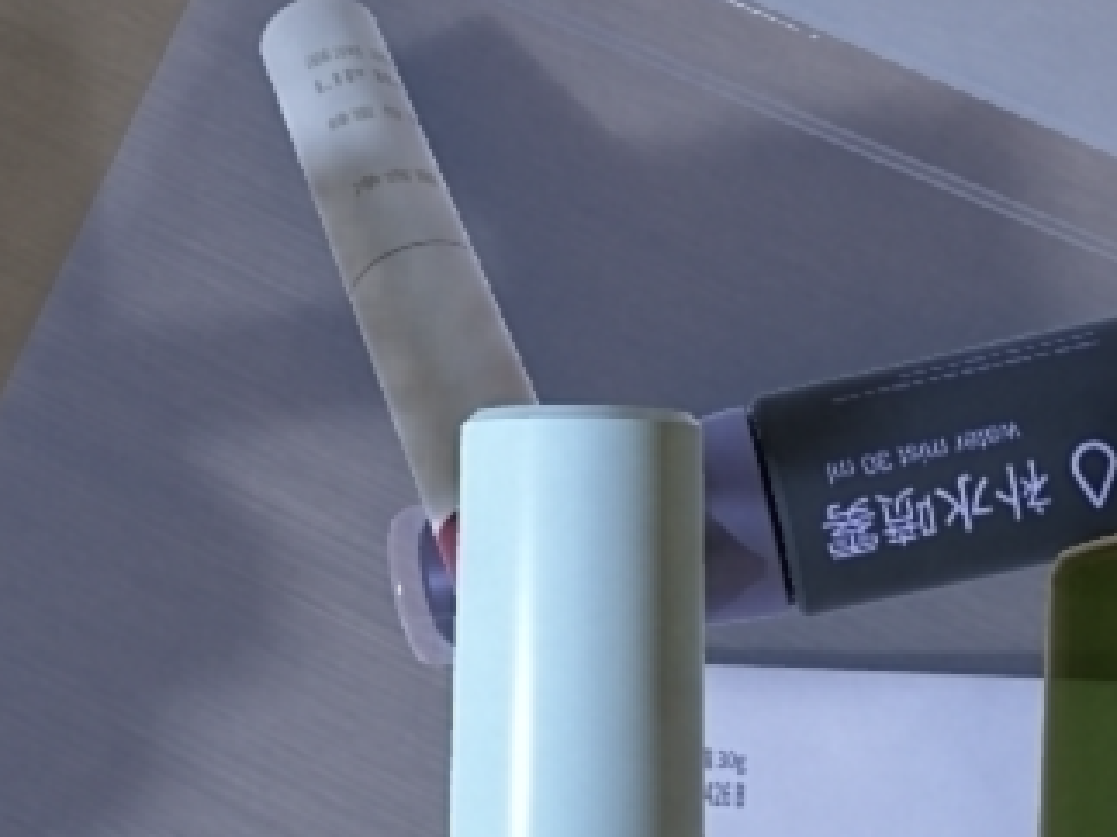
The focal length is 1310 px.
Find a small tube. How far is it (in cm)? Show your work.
Pixel: (354, 129)
Endpoints: (353, 303), (476, 259)
Size in the image = √((476 − 353)² + (303 − 259)²) = 131 px
True size ≈ 1.4 cm
Distance from the camera = focal length × true size / size in the image = 1310 × 1.4 / 131 = 14.0 cm
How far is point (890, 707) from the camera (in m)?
0.159
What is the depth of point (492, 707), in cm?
7.1
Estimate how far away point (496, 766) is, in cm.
7.1
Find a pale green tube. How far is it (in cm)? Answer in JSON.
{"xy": [561, 741], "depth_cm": 7.0}
